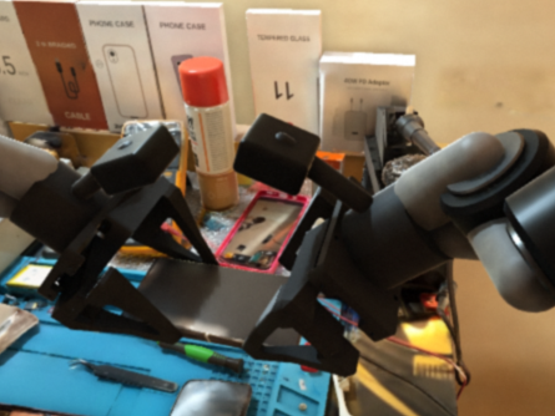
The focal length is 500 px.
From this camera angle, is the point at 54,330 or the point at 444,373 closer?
the point at 444,373

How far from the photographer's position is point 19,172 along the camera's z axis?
0.343m

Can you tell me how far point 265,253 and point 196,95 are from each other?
0.684 feet

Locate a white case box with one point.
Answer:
(135, 79)

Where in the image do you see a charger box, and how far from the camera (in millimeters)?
(349, 90), 627 millimeters

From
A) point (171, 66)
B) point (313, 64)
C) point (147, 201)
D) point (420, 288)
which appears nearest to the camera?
point (147, 201)

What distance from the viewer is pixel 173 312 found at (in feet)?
1.272

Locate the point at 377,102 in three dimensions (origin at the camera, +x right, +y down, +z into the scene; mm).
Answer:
(126, -132, 628)

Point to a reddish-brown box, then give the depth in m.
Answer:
(50,34), 0.704 m

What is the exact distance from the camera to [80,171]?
31.16 inches

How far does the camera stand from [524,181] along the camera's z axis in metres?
0.212

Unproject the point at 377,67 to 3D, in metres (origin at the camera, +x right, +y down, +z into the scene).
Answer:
(0.120, -0.168, 0.602)

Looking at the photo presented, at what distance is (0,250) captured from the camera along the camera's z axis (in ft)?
2.000

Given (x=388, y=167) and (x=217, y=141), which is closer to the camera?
(x=388, y=167)

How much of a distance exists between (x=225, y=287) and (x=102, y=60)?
1.462 ft

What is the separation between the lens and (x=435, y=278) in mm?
552

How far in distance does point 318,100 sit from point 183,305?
0.371 meters

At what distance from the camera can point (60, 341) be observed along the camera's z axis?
1.776ft

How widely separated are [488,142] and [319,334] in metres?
0.136

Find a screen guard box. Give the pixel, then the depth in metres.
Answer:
(19, 76), 0.762 metres

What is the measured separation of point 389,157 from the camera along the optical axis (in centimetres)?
57.2
